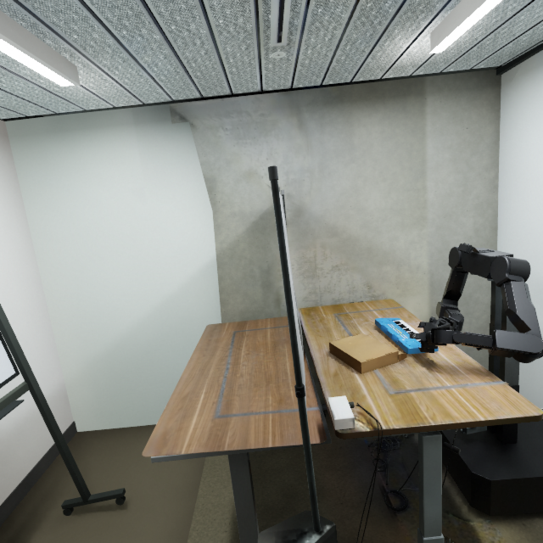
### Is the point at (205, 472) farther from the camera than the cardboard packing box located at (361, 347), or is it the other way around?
the point at (205, 472)

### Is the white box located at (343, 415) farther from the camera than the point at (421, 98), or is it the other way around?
the point at (421, 98)

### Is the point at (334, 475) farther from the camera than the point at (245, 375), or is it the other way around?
the point at (334, 475)

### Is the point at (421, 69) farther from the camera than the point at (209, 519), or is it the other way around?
the point at (421, 69)

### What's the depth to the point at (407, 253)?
2.59 m

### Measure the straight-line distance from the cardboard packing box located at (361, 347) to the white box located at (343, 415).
0.55 m

